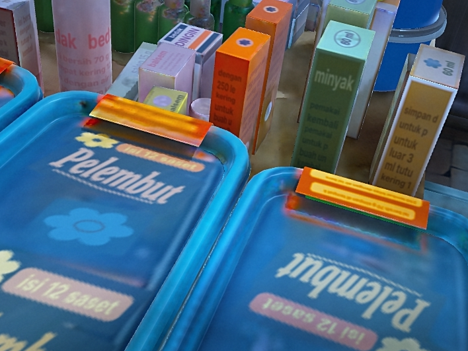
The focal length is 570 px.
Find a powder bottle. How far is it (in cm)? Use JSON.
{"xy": [76, 16], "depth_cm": 38.1}
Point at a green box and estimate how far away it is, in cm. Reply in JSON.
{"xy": [329, 84], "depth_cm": 31.3}
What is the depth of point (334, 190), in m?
0.294
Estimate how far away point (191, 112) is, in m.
0.412
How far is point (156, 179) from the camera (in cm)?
29.9
